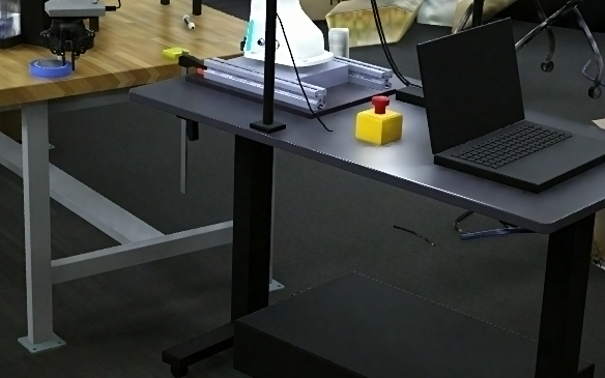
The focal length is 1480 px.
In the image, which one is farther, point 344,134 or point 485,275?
point 485,275

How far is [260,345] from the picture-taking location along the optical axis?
3482 mm

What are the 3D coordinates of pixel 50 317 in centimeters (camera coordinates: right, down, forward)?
(-64.9, 33.0, 380.2)

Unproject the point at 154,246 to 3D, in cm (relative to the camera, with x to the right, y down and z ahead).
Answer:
(-39.3, 15.5, 394.1)

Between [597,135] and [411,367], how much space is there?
66.2 cm

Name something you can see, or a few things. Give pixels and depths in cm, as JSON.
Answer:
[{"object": "emergency stop button box", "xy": [380, 134], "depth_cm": 313.7}, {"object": "laptop computer", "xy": [471, 110], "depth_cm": 314.2}, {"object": "blue tape roll", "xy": [51, 64], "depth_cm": 367.2}]

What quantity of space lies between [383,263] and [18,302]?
3.550ft

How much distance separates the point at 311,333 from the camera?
347.1cm

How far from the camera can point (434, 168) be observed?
303.2 cm

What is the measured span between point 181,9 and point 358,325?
1252 millimetres

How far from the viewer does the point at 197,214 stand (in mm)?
4709

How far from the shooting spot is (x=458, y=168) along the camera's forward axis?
3.01 meters

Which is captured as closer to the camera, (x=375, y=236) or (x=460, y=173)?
(x=460, y=173)

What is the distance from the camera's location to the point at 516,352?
11.220ft

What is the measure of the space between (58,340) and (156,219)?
2.960ft

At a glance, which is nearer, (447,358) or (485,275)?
(447,358)

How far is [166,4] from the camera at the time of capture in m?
4.35

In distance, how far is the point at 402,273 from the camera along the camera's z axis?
432.7 centimetres
